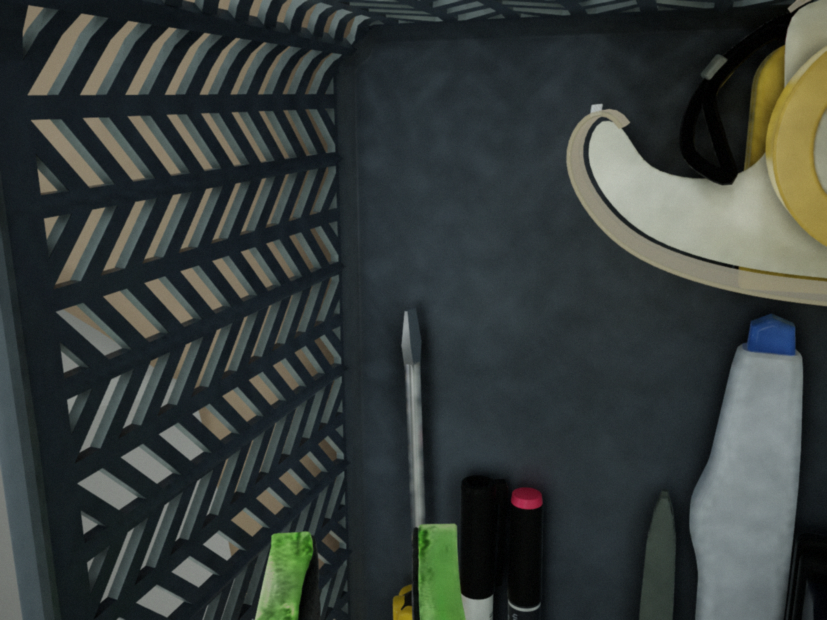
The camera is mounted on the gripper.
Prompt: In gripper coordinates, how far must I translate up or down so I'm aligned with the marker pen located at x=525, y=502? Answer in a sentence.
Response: The TCP, moving up or down in the tool frame to center on the marker pen located at x=525, y=502, needs to go 1.2 in down.

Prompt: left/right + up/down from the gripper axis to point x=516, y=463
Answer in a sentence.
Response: To center point x=516, y=463 on the tool axis, the gripper moves 1.8 in to the right and 1.0 in down.

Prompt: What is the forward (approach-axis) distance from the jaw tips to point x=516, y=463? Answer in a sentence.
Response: Only counting the approach direction, point x=516, y=463 is forward of the fingertip plane by 3.2 in.

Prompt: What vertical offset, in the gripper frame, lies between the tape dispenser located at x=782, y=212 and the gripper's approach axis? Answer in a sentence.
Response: In the wrist camera image, the vertical offset of the tape dispenser located at x=782, y=212 from the gripper's pointing line is 2.5 in up.

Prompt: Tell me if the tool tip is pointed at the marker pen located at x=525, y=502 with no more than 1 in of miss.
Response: Nope.

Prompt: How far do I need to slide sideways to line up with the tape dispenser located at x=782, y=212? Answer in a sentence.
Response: Seen from the wrist camera, the tape dispenser located at x=782, y=212 is offset from the fingertips by 3.7 in to the right.

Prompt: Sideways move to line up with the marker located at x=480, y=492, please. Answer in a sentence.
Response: Relative to the jaws, the side-to-side position of the marker located at x=480, y=492 is 1.3 in to the right.

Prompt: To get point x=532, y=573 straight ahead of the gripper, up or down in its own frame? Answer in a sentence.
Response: In gripper coordinates, pointing straight at point x=532, y=573 requires the gripper to move down.

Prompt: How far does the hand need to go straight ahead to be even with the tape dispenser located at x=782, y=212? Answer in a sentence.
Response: Only counting the approach direction, the tape dispenser located at x=782, y=212 is forward of the fingertip plane by 1.7 in.

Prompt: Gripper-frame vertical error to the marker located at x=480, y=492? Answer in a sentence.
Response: The gripper's vertical error to the marker located at x=480, y=492, expressed in its own frame, is 1.2 in down.

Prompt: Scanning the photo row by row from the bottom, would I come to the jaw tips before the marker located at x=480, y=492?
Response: Yep.

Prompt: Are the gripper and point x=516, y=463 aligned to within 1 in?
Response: Nope.

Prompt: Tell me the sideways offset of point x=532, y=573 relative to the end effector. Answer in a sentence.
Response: With respect to the gripper tips, the lateral displacement of point x=532, y=573 is 1.9 in to the right.

